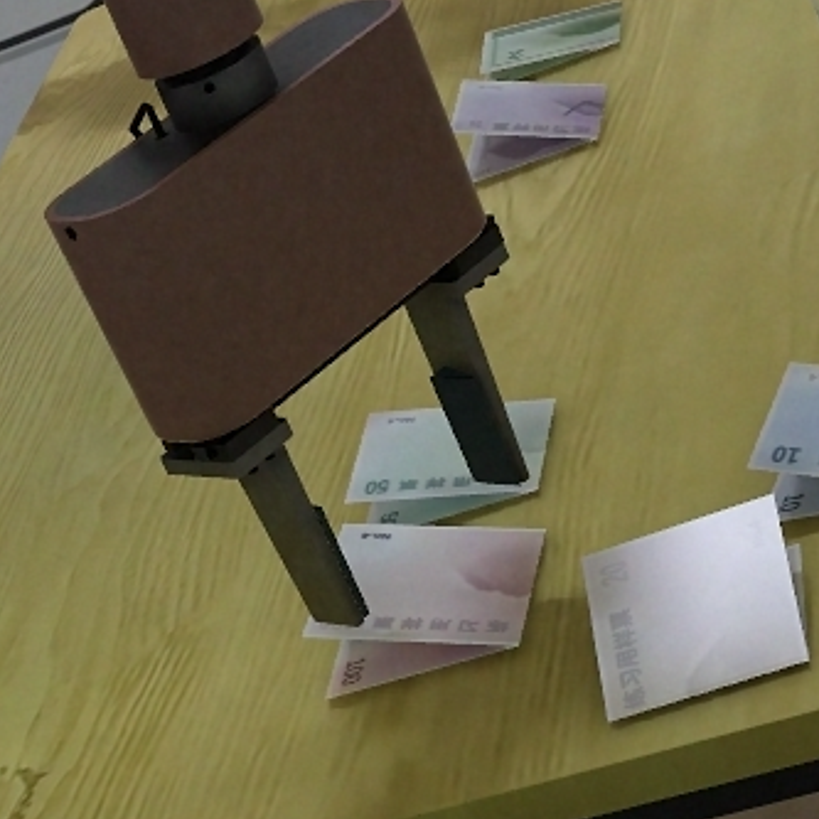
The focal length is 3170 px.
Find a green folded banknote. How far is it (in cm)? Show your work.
Position in the image: (544, 50)
Edges: (482, 60), (619, 26)
Size in the image = √((619 - 482)² + (60 - 26)²) = 141 px
Actual size ≈ 6.7 cm
Distance from the camera = focal length · actual size / size in the image = 3170 · 6.7 / 141 = 150.6 cm
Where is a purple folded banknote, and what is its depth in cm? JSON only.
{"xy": [498, 143], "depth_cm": 147.0}
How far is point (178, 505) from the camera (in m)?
1.312
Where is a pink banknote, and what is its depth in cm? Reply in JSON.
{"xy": [466, 593], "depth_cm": 111.6}
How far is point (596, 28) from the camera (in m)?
1.528
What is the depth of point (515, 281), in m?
1.340
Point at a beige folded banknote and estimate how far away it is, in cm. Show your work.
Position in the image: (741, 574)
Edges: (595, 637), (801, 573)
Size in the image = √((801 - 595)² + (637 - 573)²) = 216 px
Actual size ≈ 7.1 cm
Distance from the camera = focal length · actual size / size in the image = 3170 · 7.1 / 216 = 104.2 cm
